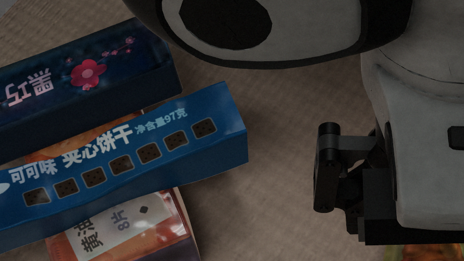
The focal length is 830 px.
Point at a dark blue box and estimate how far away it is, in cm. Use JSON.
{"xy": [19, 119], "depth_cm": 57.0}
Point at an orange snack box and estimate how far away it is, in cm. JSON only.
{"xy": [160, 236], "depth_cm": 55.2}
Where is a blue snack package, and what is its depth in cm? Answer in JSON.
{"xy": [47, 198], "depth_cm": 53.7}
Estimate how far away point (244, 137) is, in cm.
54.5
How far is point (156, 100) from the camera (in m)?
0.605
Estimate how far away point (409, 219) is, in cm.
33.1
